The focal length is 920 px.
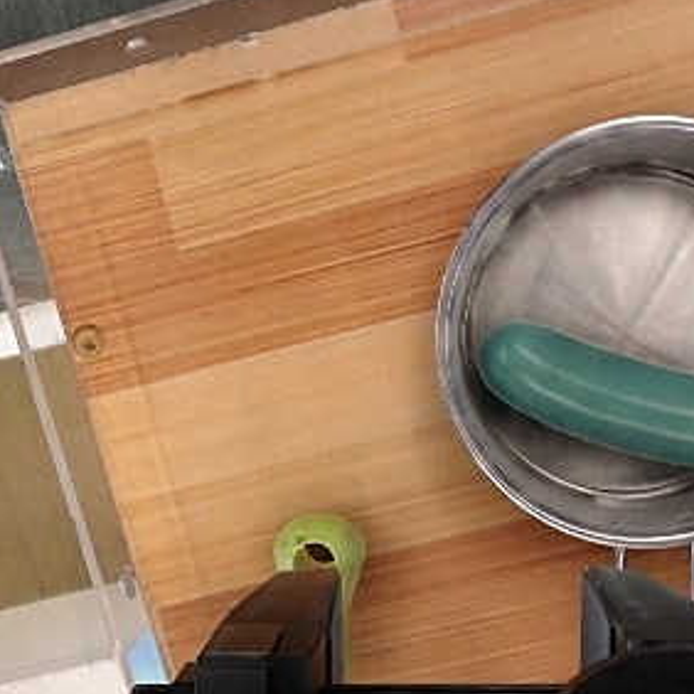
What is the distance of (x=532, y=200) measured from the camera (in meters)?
0.236

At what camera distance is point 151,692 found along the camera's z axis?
132 millimetres

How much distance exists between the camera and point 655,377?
0.703ft

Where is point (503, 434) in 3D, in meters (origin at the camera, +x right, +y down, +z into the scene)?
(0.041, 0.023, 0.239)

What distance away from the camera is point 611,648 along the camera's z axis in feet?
0.428

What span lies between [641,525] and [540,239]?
0.253 feet

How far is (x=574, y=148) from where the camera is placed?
0.684 ft

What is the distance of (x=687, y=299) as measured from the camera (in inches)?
9.15

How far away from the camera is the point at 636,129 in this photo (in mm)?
206

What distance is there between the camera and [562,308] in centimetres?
23.6

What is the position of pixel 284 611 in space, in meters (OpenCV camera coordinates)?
(-0.010, 0.042, 0.142)

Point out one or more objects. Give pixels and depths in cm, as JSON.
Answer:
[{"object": "green rounded cylinder", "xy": [648, 424], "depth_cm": 21.1}]

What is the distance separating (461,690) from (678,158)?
151mm
